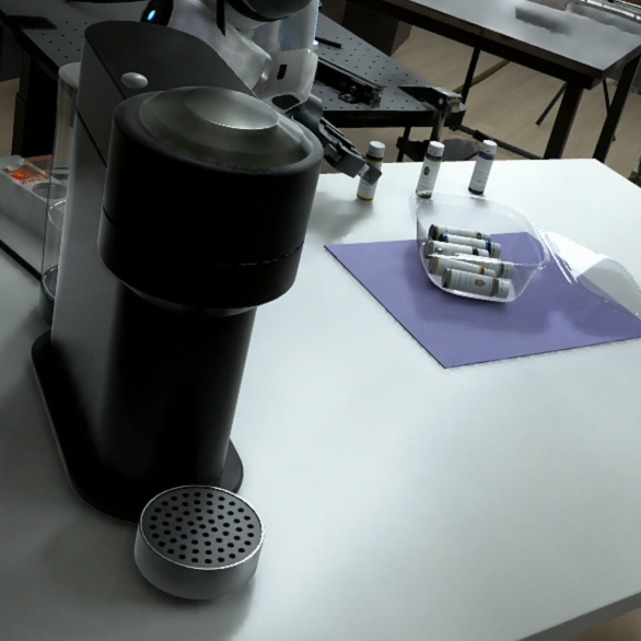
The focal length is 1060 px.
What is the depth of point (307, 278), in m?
1.19
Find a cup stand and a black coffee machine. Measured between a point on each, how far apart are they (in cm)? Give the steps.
Cup stand: at (182, 583), depth ≈ 72.0 cm
Black coffee machine: at (224, 225), depth ≈ 66.2 cm
Gap across the image ≈ 24.2 cm
Depth gap = 72.0 - 66.2 = 5.8 cm
Straight-line distance = sqrt(gap across the image^2 + depth gap^2) = sqrt(24.2^2 + 5.8^2) = 24.9 cm
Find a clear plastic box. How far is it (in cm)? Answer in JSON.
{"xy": [450, 207], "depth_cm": 134.9}
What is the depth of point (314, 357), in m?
1.05
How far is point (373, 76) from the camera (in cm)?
181.0
